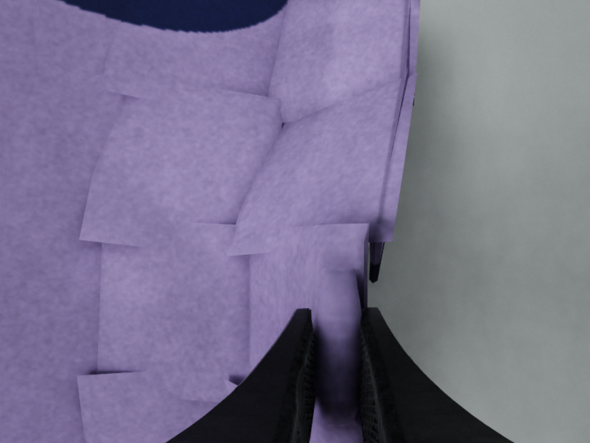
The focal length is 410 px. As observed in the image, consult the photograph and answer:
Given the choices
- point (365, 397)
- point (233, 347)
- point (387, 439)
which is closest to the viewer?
point (387, 439)

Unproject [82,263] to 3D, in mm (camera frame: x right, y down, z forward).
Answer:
(-97, 20, 205)

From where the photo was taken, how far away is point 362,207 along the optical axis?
0.487 ft

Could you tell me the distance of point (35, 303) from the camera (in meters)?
0.200

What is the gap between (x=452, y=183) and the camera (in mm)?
260

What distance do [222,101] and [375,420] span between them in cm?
17.3

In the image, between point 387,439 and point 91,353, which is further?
point 91,353

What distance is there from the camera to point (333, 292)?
0.110 meters

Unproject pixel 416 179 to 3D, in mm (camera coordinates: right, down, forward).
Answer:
(77, -26, 253)

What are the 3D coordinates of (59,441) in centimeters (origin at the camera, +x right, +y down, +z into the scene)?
(-10.7, 10.2, 20.0)

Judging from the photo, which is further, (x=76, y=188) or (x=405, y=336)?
(x=405, y=336)

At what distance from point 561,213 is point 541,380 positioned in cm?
12.2

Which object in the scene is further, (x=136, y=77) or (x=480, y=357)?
(x=480, y=357)

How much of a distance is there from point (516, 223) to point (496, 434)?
0.248 m

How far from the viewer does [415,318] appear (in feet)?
0.824

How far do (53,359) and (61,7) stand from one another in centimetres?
16.0

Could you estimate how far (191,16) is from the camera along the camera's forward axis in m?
0.218

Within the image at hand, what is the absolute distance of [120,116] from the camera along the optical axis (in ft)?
0.689

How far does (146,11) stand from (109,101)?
1.86 inches

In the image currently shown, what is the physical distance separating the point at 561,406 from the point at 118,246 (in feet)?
1.034

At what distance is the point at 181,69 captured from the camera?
0.214 meters

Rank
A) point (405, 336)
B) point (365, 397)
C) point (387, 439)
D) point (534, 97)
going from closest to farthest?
1. point (387, 439)
2. point (365, 397)
3. point (405, 336)
4. point (534, 97)

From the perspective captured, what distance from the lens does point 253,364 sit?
0.602 feet
